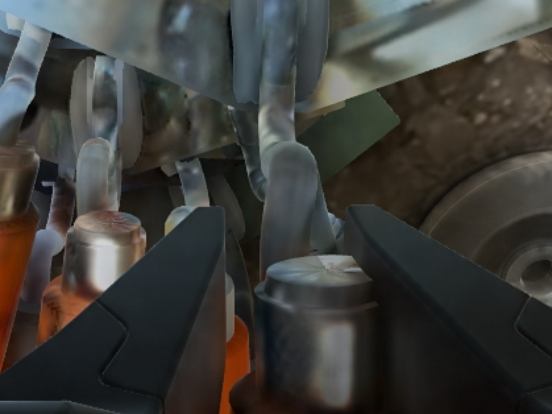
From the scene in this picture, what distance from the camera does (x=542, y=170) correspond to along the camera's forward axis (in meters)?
0.24

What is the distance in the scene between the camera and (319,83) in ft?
0.50

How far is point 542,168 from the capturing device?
242 millimetres

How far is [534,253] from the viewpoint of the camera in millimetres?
263

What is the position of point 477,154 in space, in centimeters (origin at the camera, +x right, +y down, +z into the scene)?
(6.7, -1.8, 25.2)

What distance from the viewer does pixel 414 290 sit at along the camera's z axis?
0.261ft

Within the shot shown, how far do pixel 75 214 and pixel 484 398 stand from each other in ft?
0.65

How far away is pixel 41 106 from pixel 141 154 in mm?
32

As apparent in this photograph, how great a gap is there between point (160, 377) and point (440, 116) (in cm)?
19.8

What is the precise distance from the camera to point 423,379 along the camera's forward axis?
0.08 metres

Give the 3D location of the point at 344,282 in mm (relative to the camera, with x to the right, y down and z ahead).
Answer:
(8, 9, 92)

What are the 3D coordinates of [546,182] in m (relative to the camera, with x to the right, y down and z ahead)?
(0.086, -0.009, 0.244)

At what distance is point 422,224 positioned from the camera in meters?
0.26

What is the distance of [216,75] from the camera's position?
5.88 inches

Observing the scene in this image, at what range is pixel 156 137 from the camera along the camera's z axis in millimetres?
210

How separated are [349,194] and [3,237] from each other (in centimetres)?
13.2
